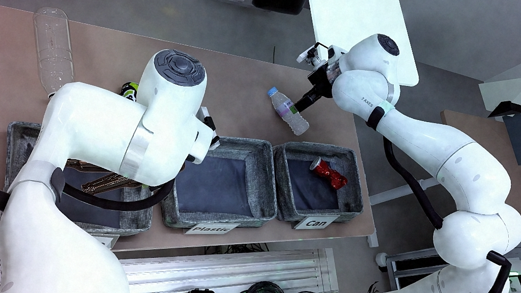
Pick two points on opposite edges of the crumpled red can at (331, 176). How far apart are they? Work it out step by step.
True size ~ 12.1 cm
Edge pixels: (313, 160), (342, 186)
Size in pixels = sqrt((342 - 313)**2 + (186 - 160)**2) = 39 px
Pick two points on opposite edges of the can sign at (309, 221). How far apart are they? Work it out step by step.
True size ~ 12.9 cm
Edge pixels: (290, 222), (332, 221)
Size in pixels = sqrt((332 - 290)**2 + (222 - 221)**2) = 42 px
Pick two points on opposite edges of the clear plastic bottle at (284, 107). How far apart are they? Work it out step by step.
True size ~ 15.3 cm
Edge pixels: (273, 93), (304, 132)
Size in pixels = sqrt((304 - 273)**2 + (132 - 93)**2) = 50 px
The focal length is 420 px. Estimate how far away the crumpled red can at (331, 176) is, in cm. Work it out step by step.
Depth = focal length * true size / size in pixels = 420 * 12.1 / 39 = 130.3 cm
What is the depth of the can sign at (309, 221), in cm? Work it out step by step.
Depth = focal length * true size / size in pixels = 420 * 12.9 / 42 = 129.0 cm
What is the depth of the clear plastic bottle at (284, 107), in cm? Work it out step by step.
Depth = focal length * true size / size in pixels = 420 * 15.3 / 50 = 128.5 cm
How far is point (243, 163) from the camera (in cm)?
119.5
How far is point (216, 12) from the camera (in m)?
2.508
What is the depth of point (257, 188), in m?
1.184
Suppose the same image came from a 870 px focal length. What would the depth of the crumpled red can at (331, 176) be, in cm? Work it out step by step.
Depth = focal length * true size / size in pixels = 870 * 12.1 / 39 = 269.9 cm
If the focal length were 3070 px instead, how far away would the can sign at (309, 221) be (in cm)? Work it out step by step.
Depth = focal length * true size / size in pixels = 3070 * 12.9 / 42 = 942.9 cm
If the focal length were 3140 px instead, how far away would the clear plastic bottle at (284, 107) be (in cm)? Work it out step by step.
Depth = focal length * true size / size in pixels = 3140 * 15.3 / 50 = 960.8 cm
